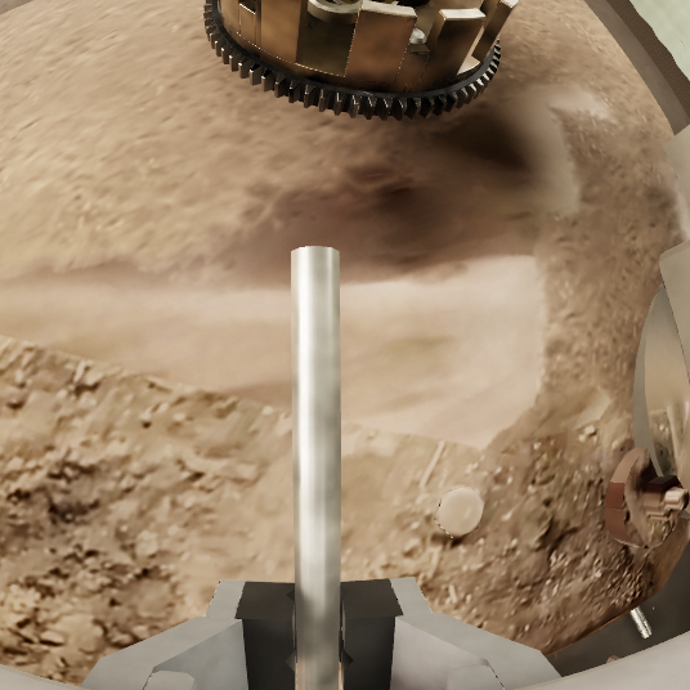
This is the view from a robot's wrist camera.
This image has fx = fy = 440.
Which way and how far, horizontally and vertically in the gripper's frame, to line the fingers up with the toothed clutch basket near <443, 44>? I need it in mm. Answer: Go 37 millimetres to the right and 143 millimetres up.
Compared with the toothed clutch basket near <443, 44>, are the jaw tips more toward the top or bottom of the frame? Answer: The jaw tips are nearer the bottom of the frame than the toothed clutch basket near <443, 44>.
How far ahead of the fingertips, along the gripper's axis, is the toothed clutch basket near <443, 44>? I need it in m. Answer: 0.018 metres from the fingertips.
